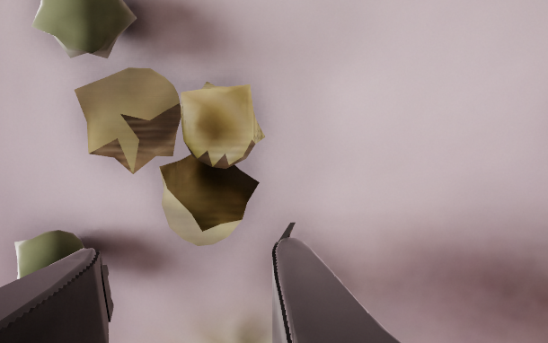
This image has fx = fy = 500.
The camera is separated from the green seed pod seen at [90, 14] by 6.6 cm.
The range from the camera to the spot at [238, 302] is 10.2 cm.
Along the camera's viewing axis, the spot at [210, 286] is 10.0 cm out.
The vector from the spot at [238, 302] to the green seed pod seen at [90, 14] has a length of 6.2 cm.
The depth of the spot at [57, 180] is 9.0 cm.
